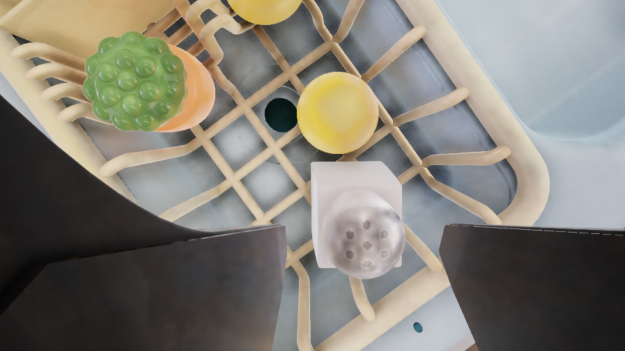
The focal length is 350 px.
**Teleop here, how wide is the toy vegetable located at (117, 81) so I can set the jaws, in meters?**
0.030 m

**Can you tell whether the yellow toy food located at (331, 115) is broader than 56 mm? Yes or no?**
no

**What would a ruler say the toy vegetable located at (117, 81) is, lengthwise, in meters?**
0.044 m

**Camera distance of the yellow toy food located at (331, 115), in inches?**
5.2 in

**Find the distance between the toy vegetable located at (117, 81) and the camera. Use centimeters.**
10.9 cm

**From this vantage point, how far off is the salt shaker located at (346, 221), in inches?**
3.8 in

